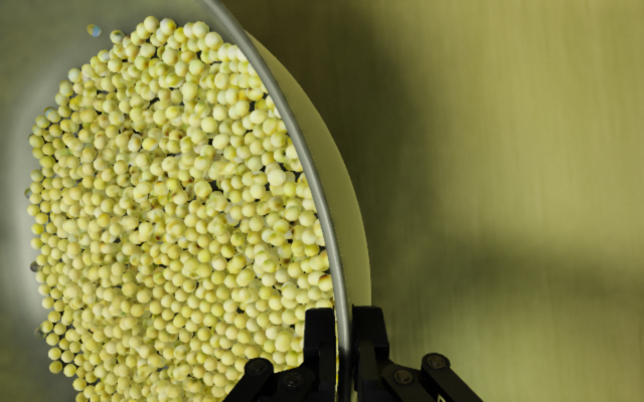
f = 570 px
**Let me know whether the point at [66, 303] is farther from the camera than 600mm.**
no

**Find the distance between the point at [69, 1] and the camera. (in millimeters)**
257mm

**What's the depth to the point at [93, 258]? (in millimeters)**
302mm

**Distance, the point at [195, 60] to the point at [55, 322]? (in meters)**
0.182m

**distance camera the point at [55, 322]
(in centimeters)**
33.1cm

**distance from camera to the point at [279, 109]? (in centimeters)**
15.5cm

